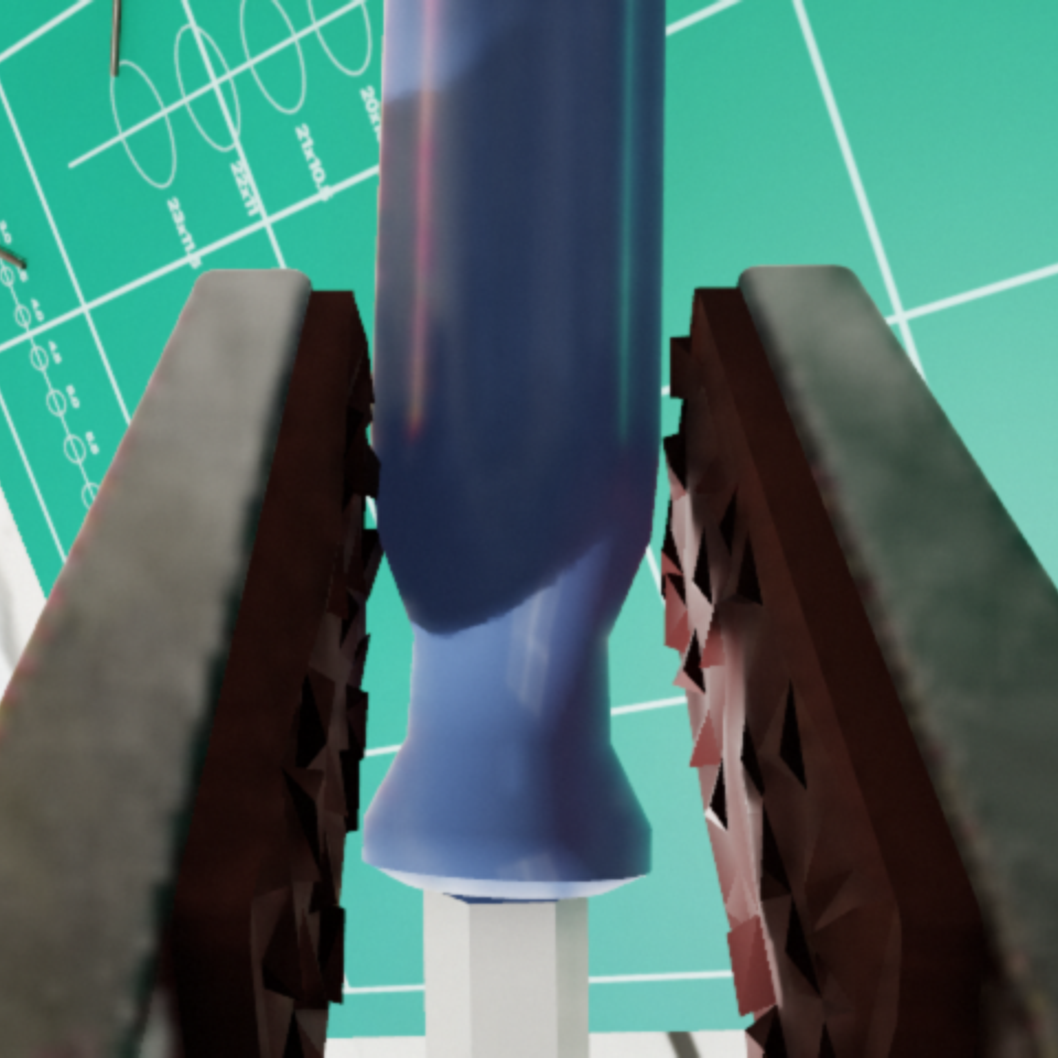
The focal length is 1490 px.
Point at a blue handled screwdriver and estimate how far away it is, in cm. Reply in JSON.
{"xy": [505, 856], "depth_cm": 6.6}
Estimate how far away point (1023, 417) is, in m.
0.21
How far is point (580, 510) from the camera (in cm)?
6.8
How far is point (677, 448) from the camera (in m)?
0.07
